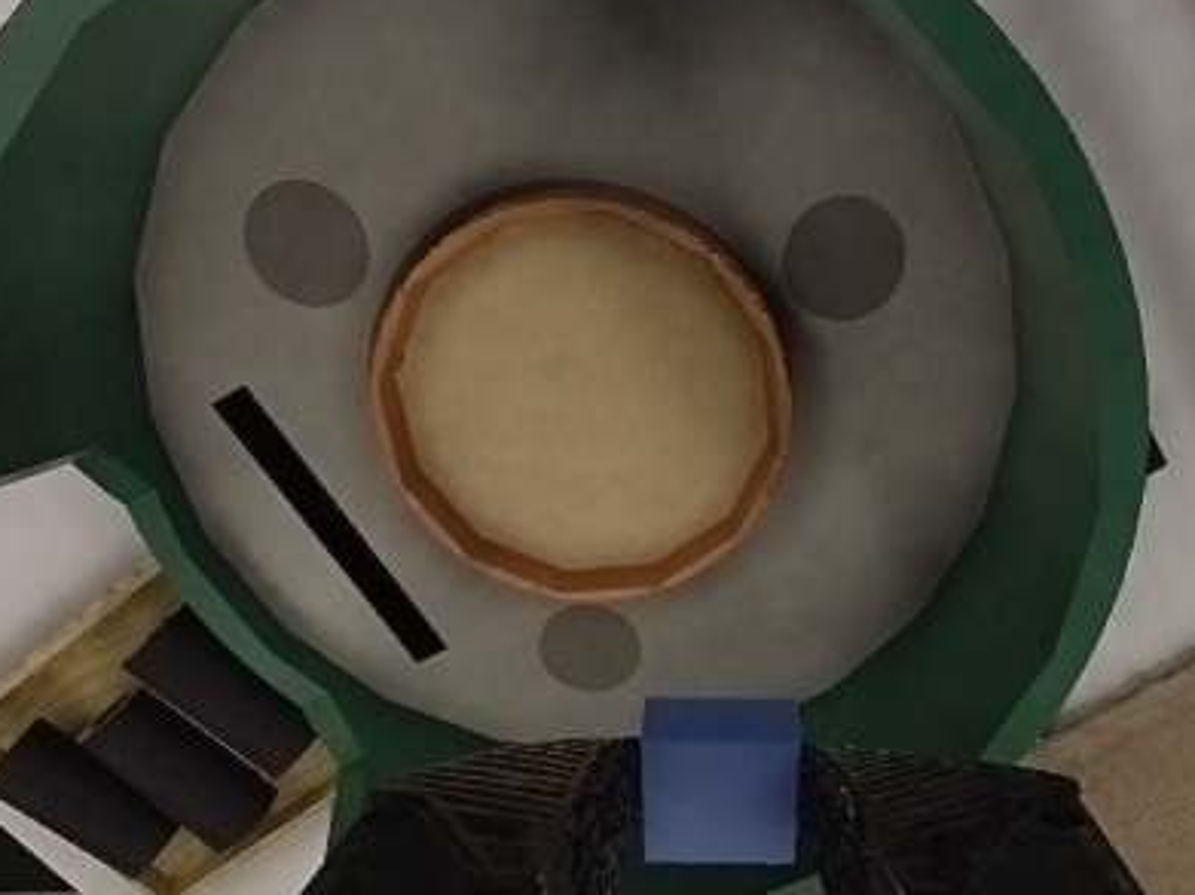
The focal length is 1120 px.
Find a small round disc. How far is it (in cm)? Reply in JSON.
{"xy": [625, 331], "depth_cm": 20.1}
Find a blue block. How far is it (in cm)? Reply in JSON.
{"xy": [713, 752], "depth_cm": 16.7}
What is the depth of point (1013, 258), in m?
0.194
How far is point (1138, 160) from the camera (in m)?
0.240
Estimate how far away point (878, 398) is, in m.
0.211
